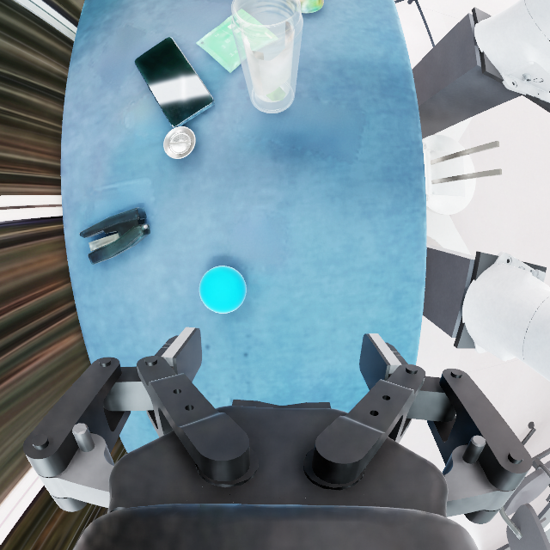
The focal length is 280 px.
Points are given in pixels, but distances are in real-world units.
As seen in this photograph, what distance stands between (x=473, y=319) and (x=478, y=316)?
14 mm

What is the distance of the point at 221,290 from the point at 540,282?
481 mm

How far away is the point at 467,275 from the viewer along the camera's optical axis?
1.313 feet

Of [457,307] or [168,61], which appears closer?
[168,61]

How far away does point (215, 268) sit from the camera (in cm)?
36.2

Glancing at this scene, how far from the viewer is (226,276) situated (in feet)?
1.15

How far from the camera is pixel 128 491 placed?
43 millimetres

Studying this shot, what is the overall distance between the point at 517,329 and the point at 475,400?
0.33m

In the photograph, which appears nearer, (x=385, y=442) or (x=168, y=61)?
(x=385, y=442)

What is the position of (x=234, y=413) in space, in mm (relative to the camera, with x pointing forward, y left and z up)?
(76, 12, -41)

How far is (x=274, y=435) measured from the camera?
0.222 feet

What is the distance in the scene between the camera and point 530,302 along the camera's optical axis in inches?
10.76

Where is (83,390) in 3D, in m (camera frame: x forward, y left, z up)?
(0.074, 0.064, -0.038)

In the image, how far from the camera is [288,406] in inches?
3.24

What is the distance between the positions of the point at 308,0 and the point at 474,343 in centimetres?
62.6

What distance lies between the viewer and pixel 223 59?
13.09 inches

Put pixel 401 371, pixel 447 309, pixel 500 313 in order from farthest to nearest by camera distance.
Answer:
pixel 447 309 > pixel 500 313 > pixel 401 371

